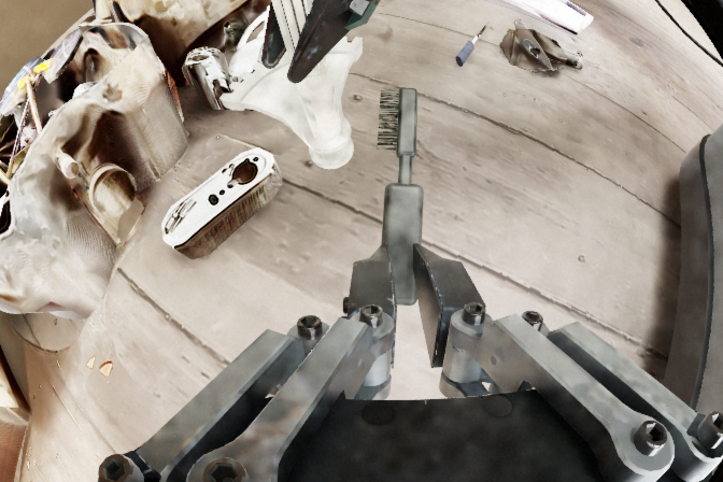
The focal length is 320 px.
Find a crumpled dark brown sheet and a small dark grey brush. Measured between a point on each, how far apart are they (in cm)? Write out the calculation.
Crumpled dark brown sheet: at (521, 40), depth ≈ 36.5 cm
Small dark grey brush: at (395, 217), depth ≈ 12.9 cm
Gap in the image plane ≈ 36.8 cm
Depth gap = 36.5 - 12.9 = 23.6 cm
Total distance = √(gap in the image plane² + depth gap²) = √(36.8² + 23.6²) = 43.7 cm
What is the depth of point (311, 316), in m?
0.063
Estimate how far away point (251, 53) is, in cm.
31.4
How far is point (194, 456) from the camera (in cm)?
2.9
